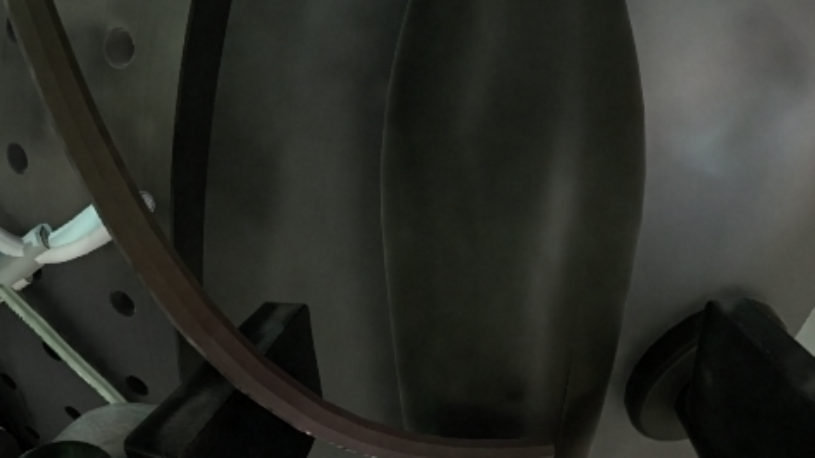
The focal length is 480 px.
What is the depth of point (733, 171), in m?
0.10
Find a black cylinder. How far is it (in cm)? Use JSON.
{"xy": [476, 159], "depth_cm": 5.1}
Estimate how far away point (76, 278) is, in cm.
7.1
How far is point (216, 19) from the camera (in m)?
0.07
